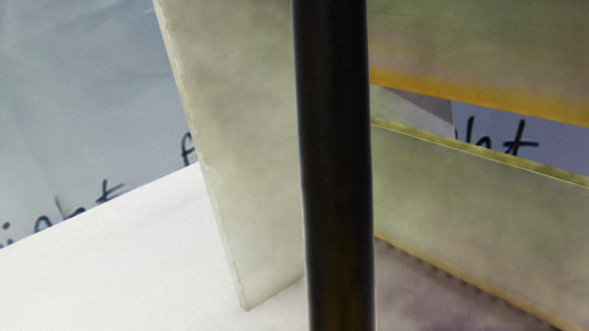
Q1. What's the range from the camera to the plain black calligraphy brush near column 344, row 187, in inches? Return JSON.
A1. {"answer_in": 3.1}

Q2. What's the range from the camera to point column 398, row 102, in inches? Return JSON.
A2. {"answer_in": 22.1}

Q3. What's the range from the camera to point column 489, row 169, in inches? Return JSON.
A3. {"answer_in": 16.8}

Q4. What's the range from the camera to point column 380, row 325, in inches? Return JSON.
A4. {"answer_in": 18.7}

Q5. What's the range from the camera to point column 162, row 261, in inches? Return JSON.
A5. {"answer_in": 24.4}

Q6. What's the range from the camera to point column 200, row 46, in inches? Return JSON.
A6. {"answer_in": 17.2}

